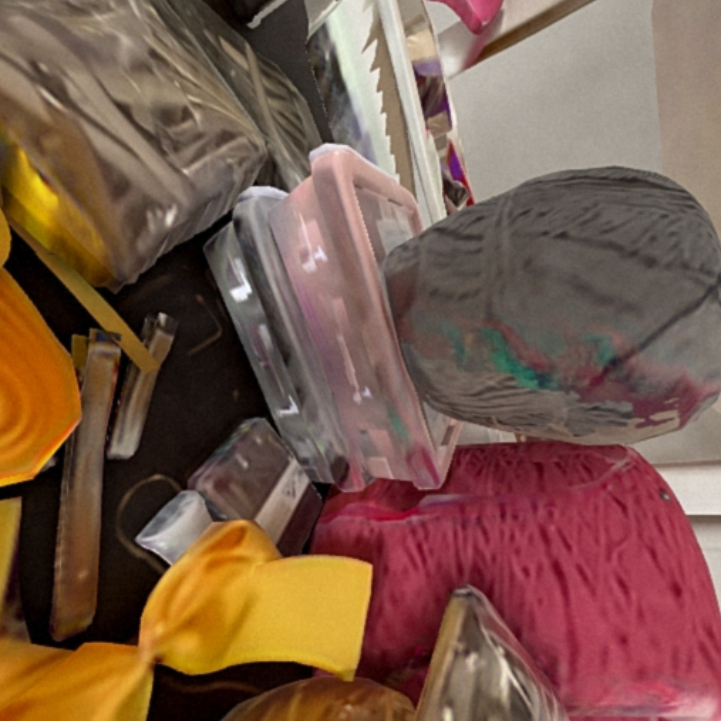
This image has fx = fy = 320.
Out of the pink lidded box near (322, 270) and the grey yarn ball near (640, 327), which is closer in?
the grey yarn ball
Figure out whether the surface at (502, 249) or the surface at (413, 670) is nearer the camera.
the surface at (502, 249)
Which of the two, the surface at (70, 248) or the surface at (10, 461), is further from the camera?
the surface at (70, 248)
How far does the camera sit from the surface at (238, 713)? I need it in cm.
approximately 9.8 centimetres
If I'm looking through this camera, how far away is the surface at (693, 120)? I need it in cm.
approximately 19.2 centimetres
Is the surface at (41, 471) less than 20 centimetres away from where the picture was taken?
yes
